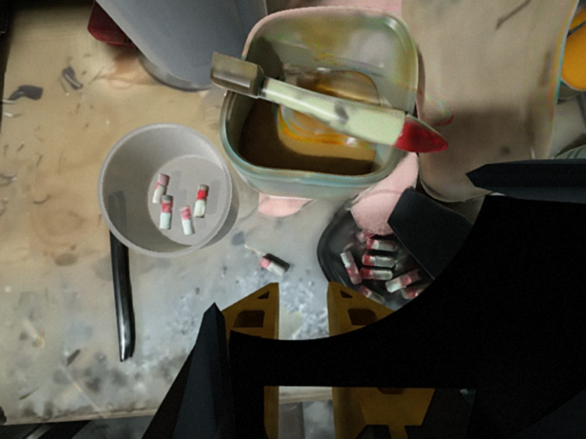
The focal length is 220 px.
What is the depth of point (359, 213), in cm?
17.0
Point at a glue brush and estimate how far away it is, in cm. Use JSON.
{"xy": [222, 75], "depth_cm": 11.3}
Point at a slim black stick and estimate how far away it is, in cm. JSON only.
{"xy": [124, 350], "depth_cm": 17.4}
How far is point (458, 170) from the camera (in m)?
0.16
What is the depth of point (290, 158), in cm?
16.9
